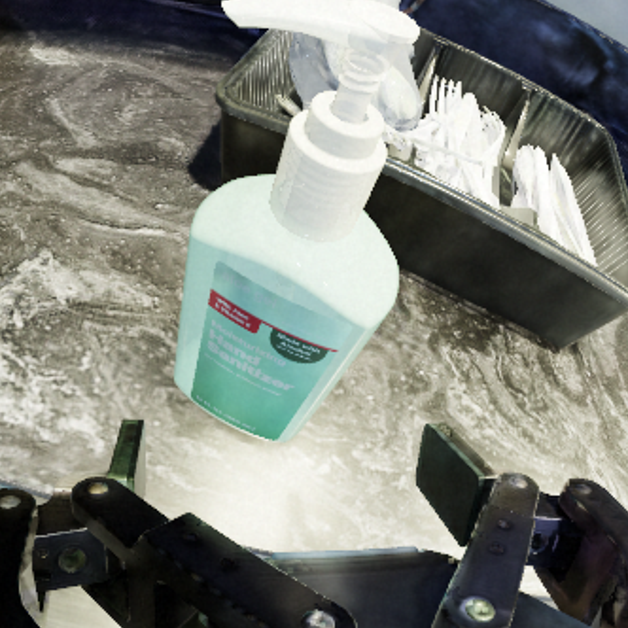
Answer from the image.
Distance from camera: which is greater, the hand sanitizer seen at (286, 294) or pixel (598, 337)? Tell me briefly.
Answer:
Pixel (598, 337) lies farther out.
How far is the knives seen at (564, 190) from me, looking through this camera? Use cm. Tell me briefly.
Answer:
Around 41.5 centimeters.
Please tell me the depth of pixel (483, 63) as seen from the camera. Use cm. Tell me briefly.
Answer:
Somewhere near 42.7 centimeters.
Find the real distance, not the image one, between the knives seen at (564, 190) and the hand sanitizer seen at (286, 294). Use cm. Tell me briefly.
Answer:
Roughly 35.4 centimeters in a straight line.
